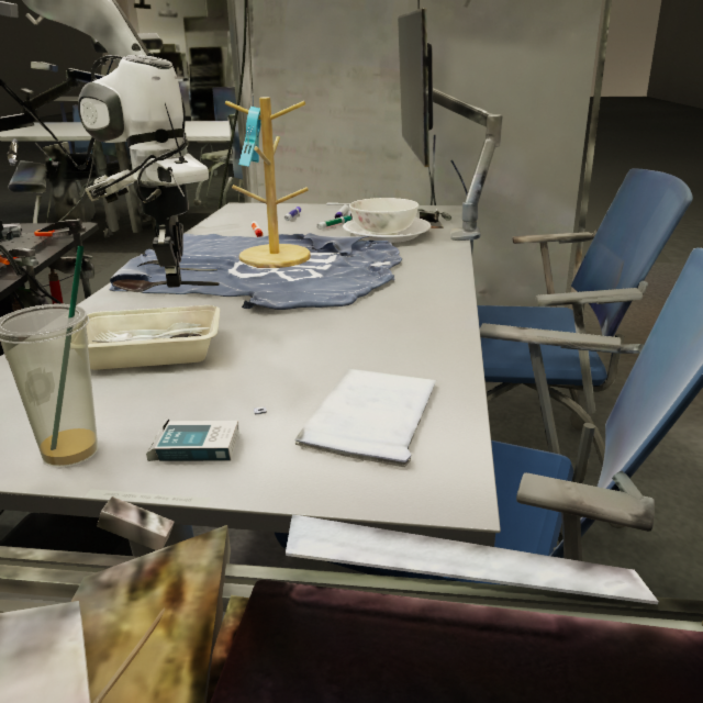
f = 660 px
**In this picture, how far from the camera is pixel (x=490, y=332)? Answer in feet. Round it. Just the number.**
4

**depth of pixel (x=616, y=280)
Answer in feet. Round it. Just the number.**
6

**Check: pixel (x=282, y=88) nearer than 16 ft to camera? Yes or no?**
yes

**Tell me the distance from the viewpoint to the cream tray near (x=97, y=325). Answer in feet. Round it. Just the number.**
4

**How far into the scene is pixel (x=533, y=103), counting from the camera? Answer in feet. Round it. Just the number.**
8

**i need the depth for pixel (x=236, y=270)
Answer in feet. Round it. Just the number.**
5

**For the log: distance between the cream tray near (x=97, y=325) and pixel (x=616, y=280)? Answer in feet. Round it. Just the number.**
4

